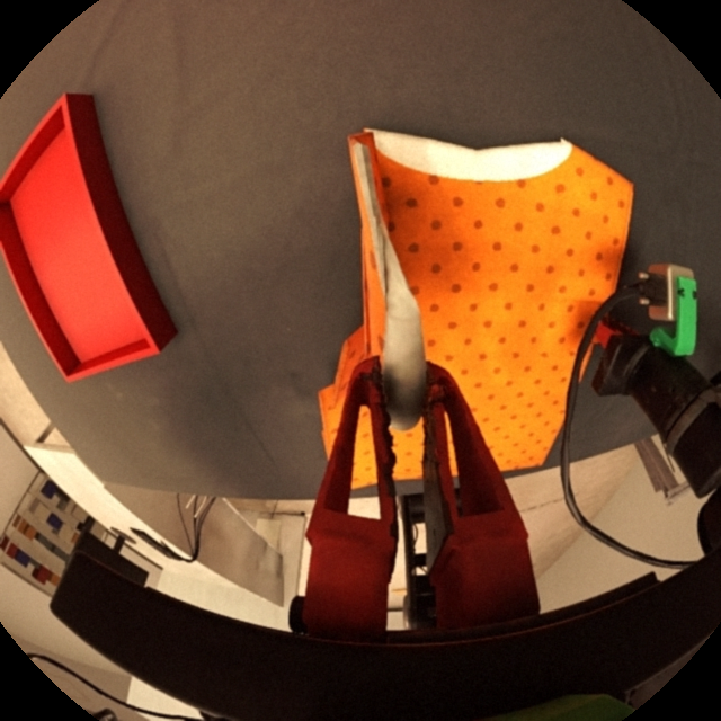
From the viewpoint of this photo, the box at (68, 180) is 18 cm away.
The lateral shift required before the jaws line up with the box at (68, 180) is 33 cm left.
